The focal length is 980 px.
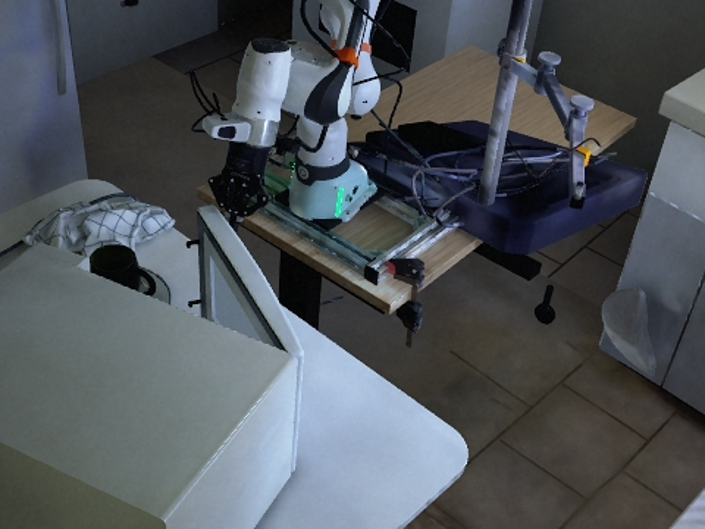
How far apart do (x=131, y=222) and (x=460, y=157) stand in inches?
31.54

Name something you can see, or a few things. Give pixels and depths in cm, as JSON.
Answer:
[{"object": "flat black box", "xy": [416, 130], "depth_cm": 245.6}]

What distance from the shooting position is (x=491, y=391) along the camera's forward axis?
2985 mm

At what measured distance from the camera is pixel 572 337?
10.504 feet

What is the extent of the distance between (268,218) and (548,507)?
3.660 feet

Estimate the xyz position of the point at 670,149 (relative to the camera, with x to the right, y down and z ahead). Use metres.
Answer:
(0.845, -0.306, 2.586)

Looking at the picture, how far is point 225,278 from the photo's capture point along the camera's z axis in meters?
1.771

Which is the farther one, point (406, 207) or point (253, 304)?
point (406, 207)

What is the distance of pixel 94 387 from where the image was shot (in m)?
1.472

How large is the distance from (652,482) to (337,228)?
121.1 centimetres

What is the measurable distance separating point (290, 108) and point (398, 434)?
637 mm

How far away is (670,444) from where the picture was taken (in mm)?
2872

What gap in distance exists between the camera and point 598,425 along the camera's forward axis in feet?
9.546

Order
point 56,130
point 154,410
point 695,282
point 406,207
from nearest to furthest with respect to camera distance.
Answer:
point 154,410
point 406,207
point 695,282
point 56,130

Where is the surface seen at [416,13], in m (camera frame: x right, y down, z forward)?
(0.229, -0.897, 3.518)

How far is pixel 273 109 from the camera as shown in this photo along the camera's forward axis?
173.5cm

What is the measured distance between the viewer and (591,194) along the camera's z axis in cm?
233.6

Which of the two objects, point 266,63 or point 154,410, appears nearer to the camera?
point 154,410
